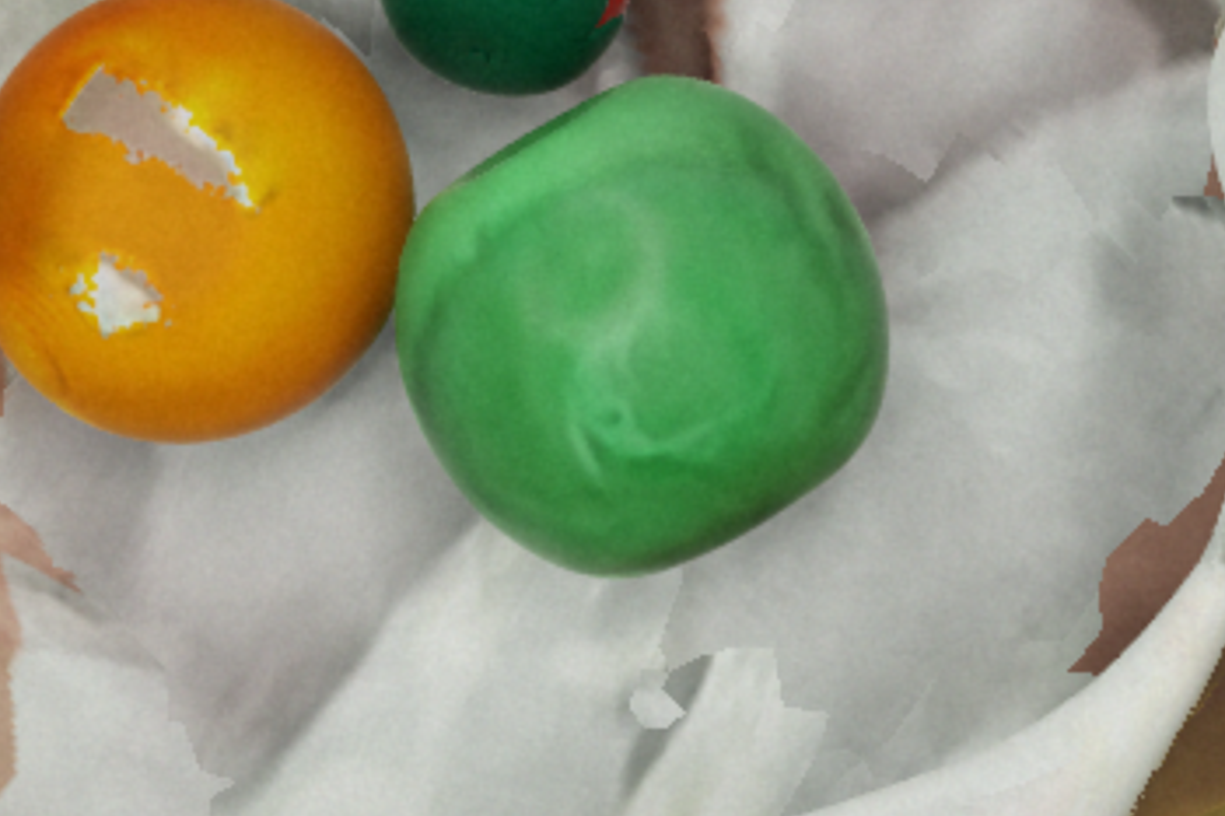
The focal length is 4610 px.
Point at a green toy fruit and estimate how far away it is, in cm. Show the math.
Location: (624, 295)
Edge pixels: (434, 455), (853, 203)
Span in the image = √((853 − 434)² + (455 − 203)²) = 489 px
Actual span ≈ 7.6 cm
Distance = focal length × actual span ÷ span in the image = 4610 × 7.6 ÷ 489 = 71.6 cm
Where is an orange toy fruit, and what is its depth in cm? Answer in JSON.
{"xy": [106, 232], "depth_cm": 71.0}
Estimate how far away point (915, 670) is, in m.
0.755
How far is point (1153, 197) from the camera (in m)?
0.762
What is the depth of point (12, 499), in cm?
76.9
